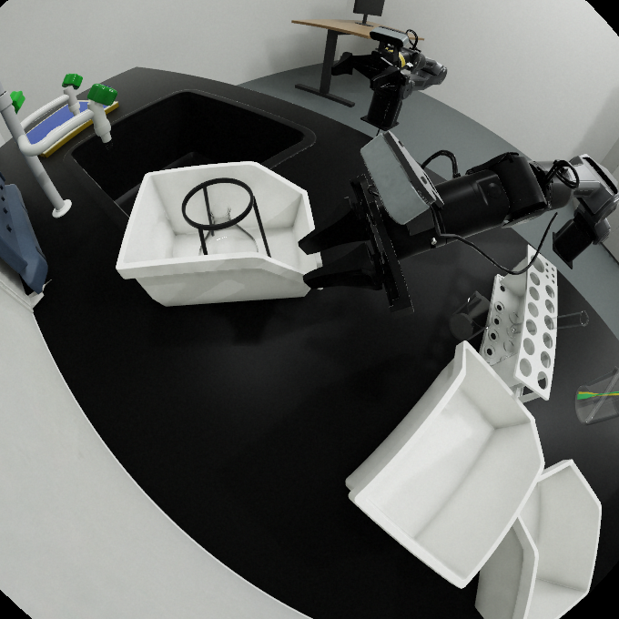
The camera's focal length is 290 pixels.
The actual distance between the large clear glass beaker at 590,410 and the black tripod stand at 238,183 is close to 65.8 cm.
Depth comparison of the white bin at 417,482 and the small clear glass beaker at 476,308: the farther is the small clear glass beaker.
Straight-line distance, the white bin at 417,482 to the small clear glass beaker at 476,308: 25.3 cm.
